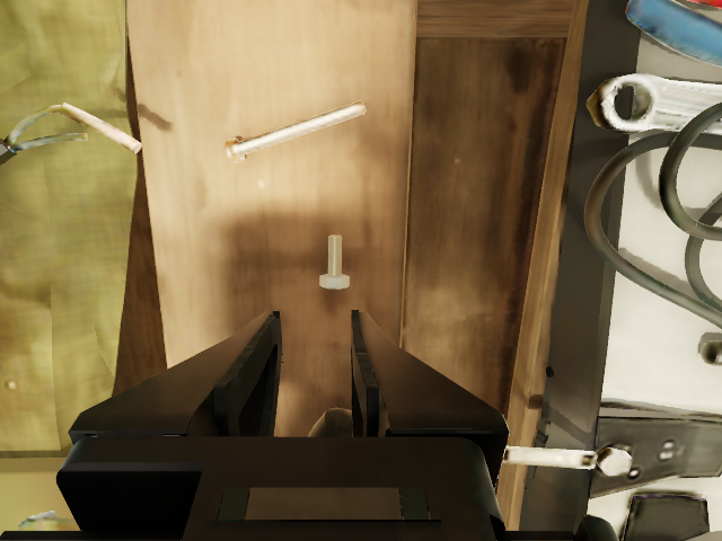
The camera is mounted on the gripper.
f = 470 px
If I'm looking through this camera, how far away is the cable at pixel column 670, row 167?
Answer: roughly 139 millimeters
Say which is nearer to the lens: the spot at pixel column 548, row 478 or the short bolt at pixel column 333, row 283.
Answer: the short bolt at pixel column 333, row 283
distance from the cable at pixel column 670, row 167 to the short bolt at pixel column 333, row 283?
Answer: roughly 110 millimeters
Tell me the distance between the camera and the long screw at pixel column 255, row 142.
Answer: roughly 157 millimeters
